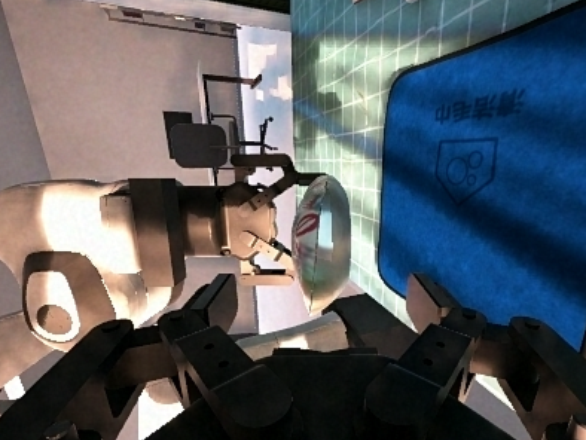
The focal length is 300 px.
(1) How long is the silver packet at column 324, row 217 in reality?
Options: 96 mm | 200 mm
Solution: 96 mm
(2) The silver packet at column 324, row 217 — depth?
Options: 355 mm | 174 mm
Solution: 174 mm
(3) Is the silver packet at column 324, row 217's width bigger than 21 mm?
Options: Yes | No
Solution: Yes
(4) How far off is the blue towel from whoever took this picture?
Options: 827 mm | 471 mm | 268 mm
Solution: 268 mm
